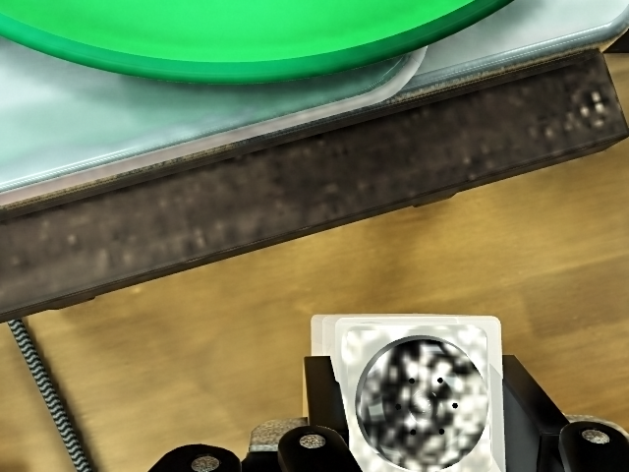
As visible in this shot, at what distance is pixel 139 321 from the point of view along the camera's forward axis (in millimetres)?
292

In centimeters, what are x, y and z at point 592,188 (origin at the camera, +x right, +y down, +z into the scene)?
(12.3, -2.1, 30.2)

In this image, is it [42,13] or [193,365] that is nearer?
[42,13]

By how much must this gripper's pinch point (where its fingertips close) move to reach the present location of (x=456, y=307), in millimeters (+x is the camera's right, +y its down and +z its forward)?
(39, -7, 127)

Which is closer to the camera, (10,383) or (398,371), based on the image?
(398,371)

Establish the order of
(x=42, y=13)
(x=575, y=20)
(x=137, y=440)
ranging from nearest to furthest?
1. (x=42, y=13)
2. (x=575, y=20)
3. (x=137, y=440)

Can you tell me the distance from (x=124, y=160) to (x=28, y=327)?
19.2cm

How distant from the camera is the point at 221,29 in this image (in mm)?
121

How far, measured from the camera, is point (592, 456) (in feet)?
0.38

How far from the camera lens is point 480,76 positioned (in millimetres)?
140

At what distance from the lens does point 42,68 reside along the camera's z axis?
12.8cm

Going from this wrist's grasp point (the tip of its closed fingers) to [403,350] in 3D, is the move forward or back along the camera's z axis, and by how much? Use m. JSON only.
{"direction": "back", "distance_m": 0.020}

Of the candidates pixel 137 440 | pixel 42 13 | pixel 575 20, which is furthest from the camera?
pixel 137 440

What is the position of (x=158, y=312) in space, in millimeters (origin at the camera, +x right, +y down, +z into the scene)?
(-67, 33, 292)

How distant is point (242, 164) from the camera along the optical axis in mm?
153

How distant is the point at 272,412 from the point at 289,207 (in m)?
0.16

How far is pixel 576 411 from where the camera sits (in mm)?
290

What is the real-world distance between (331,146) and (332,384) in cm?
5.3

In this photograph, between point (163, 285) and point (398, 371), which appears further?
point (163, 285)

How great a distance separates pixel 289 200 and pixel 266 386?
0.16m

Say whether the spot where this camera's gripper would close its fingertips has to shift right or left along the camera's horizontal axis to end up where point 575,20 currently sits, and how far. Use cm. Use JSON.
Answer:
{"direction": "right", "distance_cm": 3.1}

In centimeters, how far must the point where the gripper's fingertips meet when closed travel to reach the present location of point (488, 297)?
13.8

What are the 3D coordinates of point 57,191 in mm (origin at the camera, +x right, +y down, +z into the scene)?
(-51, -9, 135)

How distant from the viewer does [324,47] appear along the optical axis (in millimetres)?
114

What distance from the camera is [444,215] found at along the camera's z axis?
29.9 cm

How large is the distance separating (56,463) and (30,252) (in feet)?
0.55

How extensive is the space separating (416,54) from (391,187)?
3.2cm
